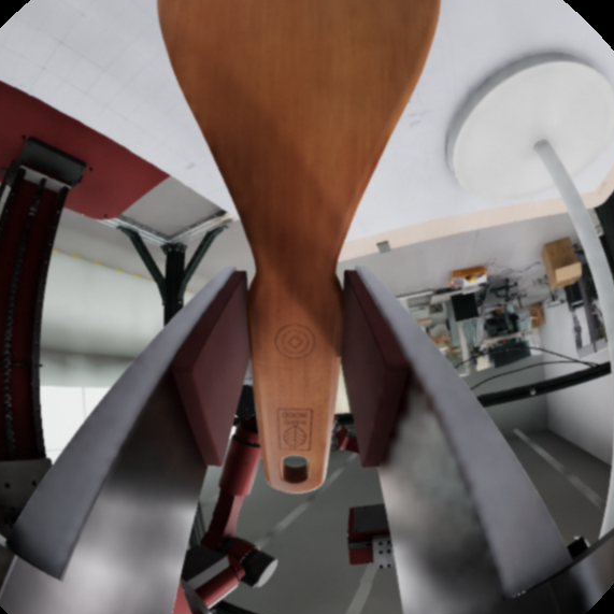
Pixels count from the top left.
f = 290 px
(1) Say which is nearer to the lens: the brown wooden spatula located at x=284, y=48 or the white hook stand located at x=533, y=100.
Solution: brown wooden spatula
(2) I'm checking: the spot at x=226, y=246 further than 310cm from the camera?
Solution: no
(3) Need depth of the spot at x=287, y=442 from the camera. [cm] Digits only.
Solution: 8.8
